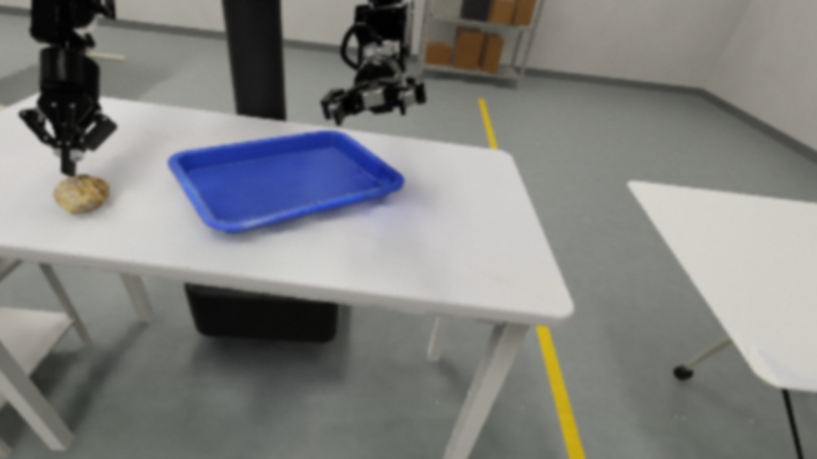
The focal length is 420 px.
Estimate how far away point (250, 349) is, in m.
1.44
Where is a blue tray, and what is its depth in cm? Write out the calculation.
Location: (248, 185)
Edges: (186, 195), (390, 165)
Size in the image = sqrt((390 - 186)^2 + (195 - 165)^2) = 206 px
True size ≈ 38.1 cm
Distance from the camera = focal length * true size / size in the image = 420 * 38.1 / 206 = 77.7 cm
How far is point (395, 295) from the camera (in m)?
0.61
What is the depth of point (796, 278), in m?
0.76
